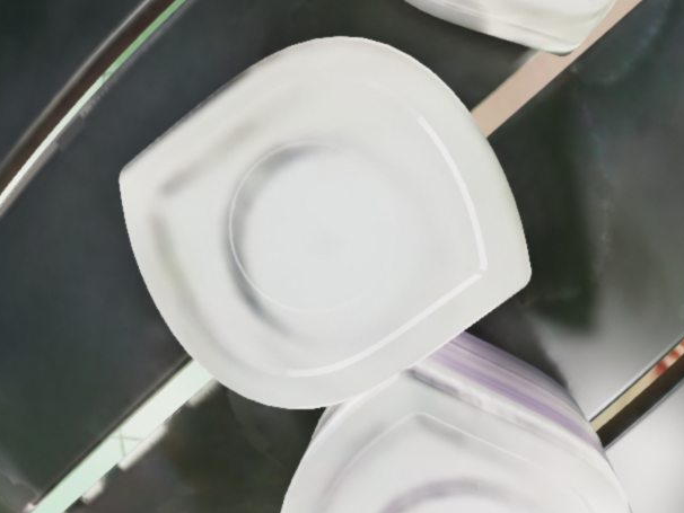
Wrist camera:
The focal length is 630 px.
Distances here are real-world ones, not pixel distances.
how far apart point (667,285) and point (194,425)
104 mm
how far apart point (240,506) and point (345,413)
64 mm
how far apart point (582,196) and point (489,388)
46 mm
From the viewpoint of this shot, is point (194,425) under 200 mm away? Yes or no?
Yes
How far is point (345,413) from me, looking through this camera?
87 mm
